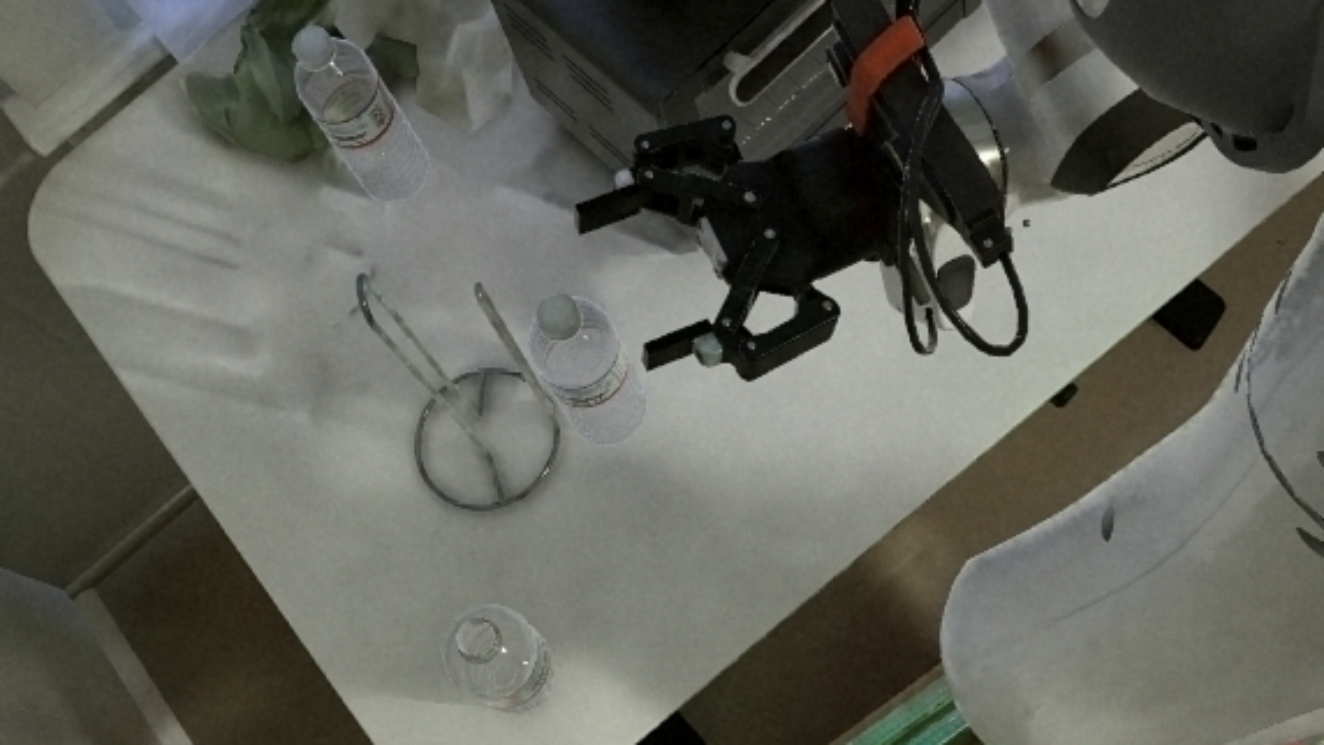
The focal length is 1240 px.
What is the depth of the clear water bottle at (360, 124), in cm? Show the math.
Actual span: about 6.3 cm
Endpoints: (331, 144), (395, 102)
Apparent span = sqrt((395 - 331)^2 + (144 - 102)^2) = 77 px
Distance = focal length * actual span / apparent span = 1240 * 6.3 / 77 = 101.5 cm
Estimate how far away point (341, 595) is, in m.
1.019
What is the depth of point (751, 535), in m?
0.960
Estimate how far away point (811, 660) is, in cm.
165.7
